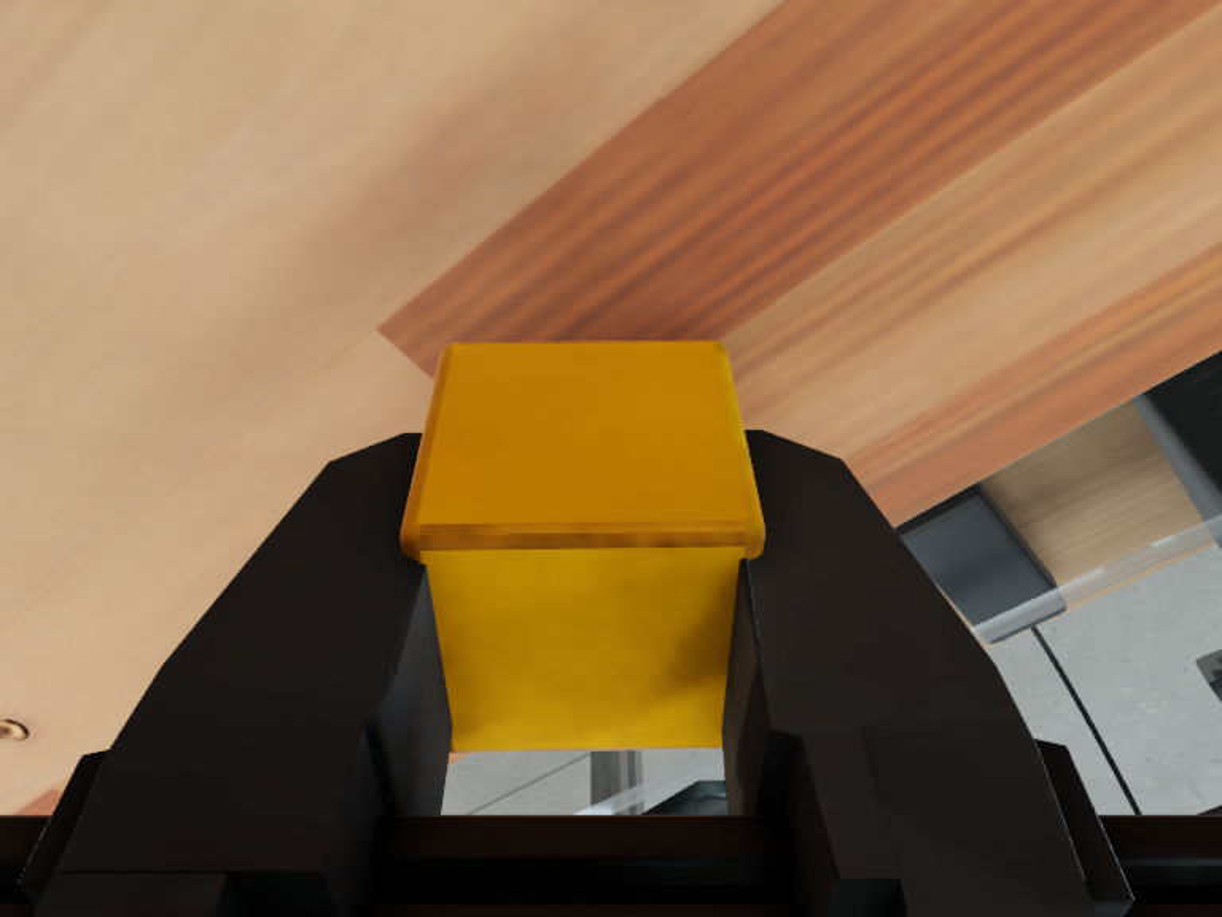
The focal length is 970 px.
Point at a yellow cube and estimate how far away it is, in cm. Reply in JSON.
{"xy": [519, 502], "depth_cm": 8.0}
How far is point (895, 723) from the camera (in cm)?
6.5
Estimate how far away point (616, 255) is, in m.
0.13
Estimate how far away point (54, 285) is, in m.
0.13
